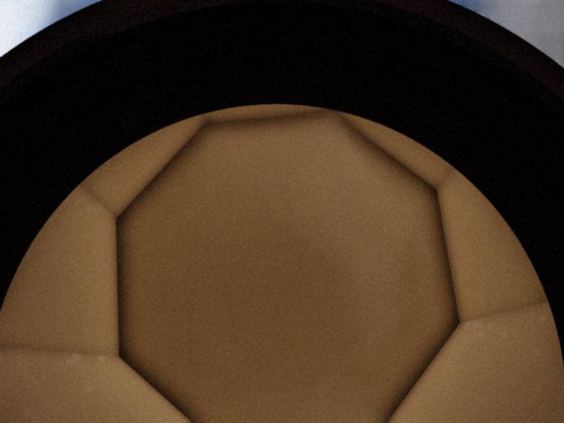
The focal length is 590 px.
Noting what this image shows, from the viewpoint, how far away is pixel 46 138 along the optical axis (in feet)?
0.057

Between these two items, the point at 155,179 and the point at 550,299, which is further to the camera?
the point at 155,179

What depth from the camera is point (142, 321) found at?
4.1 cm

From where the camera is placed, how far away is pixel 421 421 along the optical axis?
0.106 feet

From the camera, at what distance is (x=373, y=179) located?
44 millimetres

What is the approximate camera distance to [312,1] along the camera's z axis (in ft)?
0.056

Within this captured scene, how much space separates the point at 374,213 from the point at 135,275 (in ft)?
0.058

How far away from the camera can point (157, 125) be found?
1.8cm

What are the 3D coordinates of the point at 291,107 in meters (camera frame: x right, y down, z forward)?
(0.001, -0.008, 0.044)

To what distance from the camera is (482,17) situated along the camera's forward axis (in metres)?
0.017

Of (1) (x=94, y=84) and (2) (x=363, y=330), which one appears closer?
(1) (x=94, y=84)

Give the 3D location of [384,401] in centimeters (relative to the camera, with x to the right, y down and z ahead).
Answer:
(0.7, 1.3, 4.0)

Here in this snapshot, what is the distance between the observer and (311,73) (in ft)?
0.059

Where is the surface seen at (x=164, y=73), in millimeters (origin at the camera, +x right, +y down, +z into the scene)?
(-4, -4, 18)

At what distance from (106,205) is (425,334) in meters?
0.024

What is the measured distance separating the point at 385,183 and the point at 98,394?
2.5cm

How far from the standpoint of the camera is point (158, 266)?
0.042 m

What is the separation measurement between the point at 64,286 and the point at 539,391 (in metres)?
0.023

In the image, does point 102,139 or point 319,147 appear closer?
point 102,139
